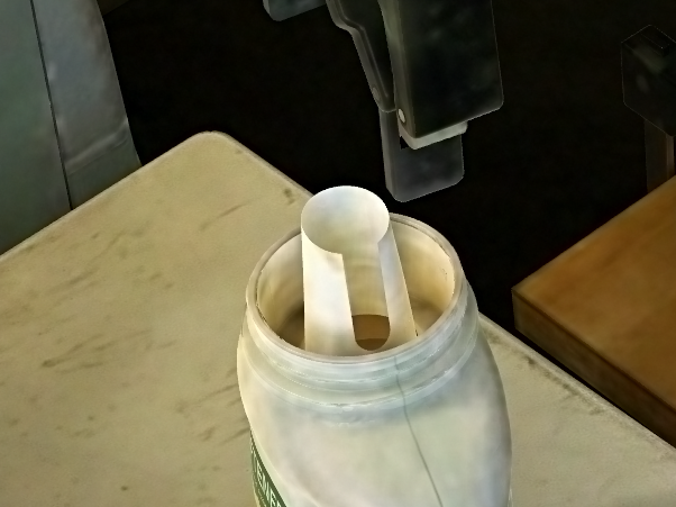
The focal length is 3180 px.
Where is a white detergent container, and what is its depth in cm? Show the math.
Pixel: (403, 340)
Endpoints: (240, 391), (500, 376)
Size in the image = √((500 - 240)² + (391 - 376)²) = 260 px
True size ≈ 8.1 cm
Distance = focal length × true size / size in the image = 3180 × 8.1 / 260 = 99.1 cm
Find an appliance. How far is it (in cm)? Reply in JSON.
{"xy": [91, 60], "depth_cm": 139.0}
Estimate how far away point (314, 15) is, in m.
2.831
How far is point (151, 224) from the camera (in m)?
1.278
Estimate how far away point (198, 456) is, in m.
1.184
